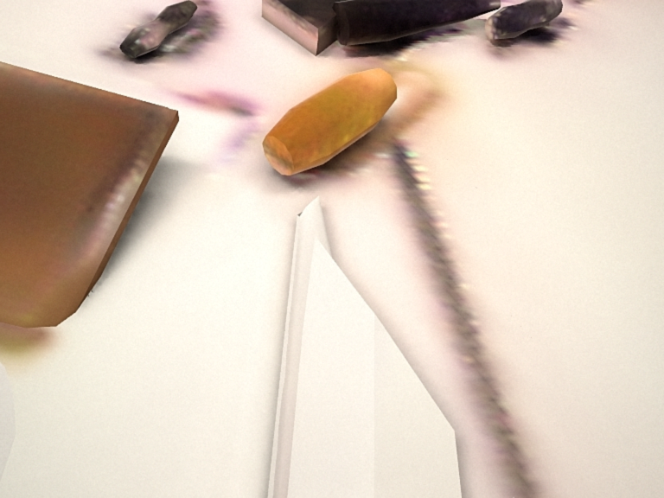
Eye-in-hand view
The point at 28,95 and the small dark cylinder at pixel 500,26: which is further from the camera?
Answer: The small dark cylinder at pixel 500,26.
The point at 110,164 and the white flat panel at pixel 403,441: which is further from the camera?
Answer: The point at 110,164.
The point at 440,439 and the point at 297,36: which is further from the camera?
Answer: The point at 297,36.
The point at 152,127 and the point at 310,456: which is further from the camera?
Answer: The point at 152,127.
Estimate depth: the point at 373,331. Use m.
Answer: 0.304 meters.
